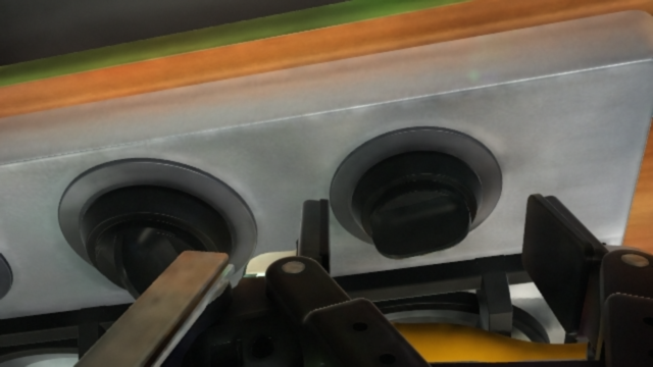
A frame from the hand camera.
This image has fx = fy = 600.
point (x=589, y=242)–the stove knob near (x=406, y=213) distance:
2.0 in.
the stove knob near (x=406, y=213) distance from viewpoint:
6.6 in.
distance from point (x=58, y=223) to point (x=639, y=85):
6.7 in.
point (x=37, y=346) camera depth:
9.1 in.
